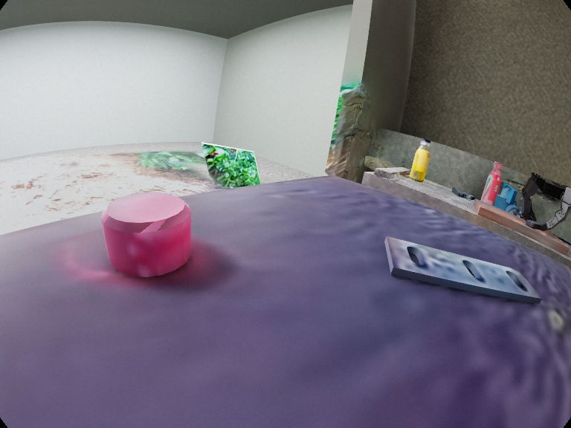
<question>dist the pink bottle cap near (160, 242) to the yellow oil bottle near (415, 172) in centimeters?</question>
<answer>89.2 cm.</answer>
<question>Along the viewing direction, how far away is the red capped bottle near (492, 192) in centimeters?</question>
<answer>63.5 cm.</answer>
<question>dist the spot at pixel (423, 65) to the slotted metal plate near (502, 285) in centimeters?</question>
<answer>208.4 cm.</answer>
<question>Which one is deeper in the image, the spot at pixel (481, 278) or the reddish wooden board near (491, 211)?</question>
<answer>The reddish wooden board near (491, 211).</answer>
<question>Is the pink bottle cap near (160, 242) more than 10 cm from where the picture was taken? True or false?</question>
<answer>False.</answer>
